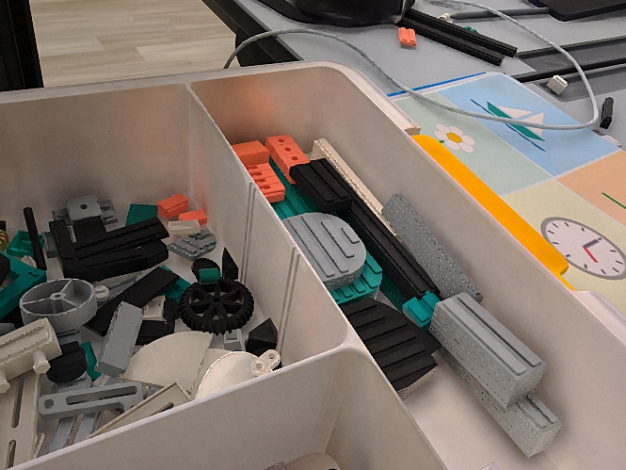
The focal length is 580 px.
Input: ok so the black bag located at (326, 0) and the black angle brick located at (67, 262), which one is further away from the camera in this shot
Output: the black bag
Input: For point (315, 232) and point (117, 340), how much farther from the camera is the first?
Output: 5.2 cm
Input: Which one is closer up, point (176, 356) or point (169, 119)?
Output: point (176, 356)
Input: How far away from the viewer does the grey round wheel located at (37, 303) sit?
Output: 26.9 cm
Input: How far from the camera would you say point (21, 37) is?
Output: 71.0 cm
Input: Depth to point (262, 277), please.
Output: 28.6 cm
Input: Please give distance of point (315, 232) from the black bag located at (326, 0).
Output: 39.0 cm
